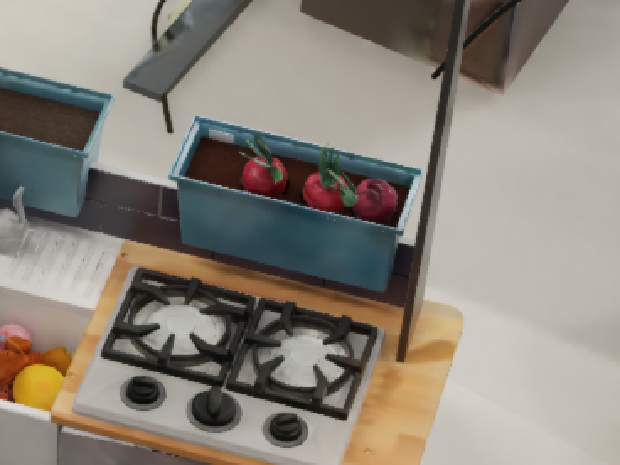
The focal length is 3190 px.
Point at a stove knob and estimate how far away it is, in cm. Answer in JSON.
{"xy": [147, 391], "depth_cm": 340.4}
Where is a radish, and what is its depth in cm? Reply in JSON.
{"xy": [265, 167], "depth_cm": 345.3}
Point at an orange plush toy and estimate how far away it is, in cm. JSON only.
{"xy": [2, 371], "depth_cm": 349.4}
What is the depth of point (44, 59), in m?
4.677
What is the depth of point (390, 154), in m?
4.574
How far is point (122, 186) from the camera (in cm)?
354.8
